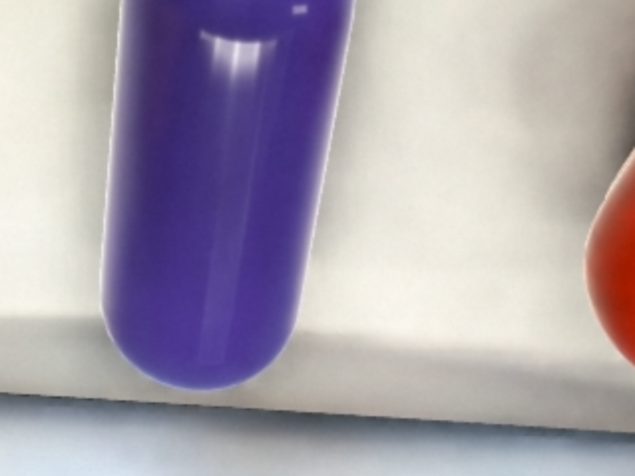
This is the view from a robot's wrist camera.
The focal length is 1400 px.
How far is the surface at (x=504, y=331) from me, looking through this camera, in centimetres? 21.3 centimetres from the camera.
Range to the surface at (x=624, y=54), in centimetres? 18.7 centimetres, roughly.
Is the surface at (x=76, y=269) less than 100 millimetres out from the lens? No.
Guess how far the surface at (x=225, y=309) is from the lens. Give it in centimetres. I'd say 17.1 centimetres.
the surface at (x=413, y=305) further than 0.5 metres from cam No.
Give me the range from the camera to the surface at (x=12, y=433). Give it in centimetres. It's about 20.9 centimetres away.
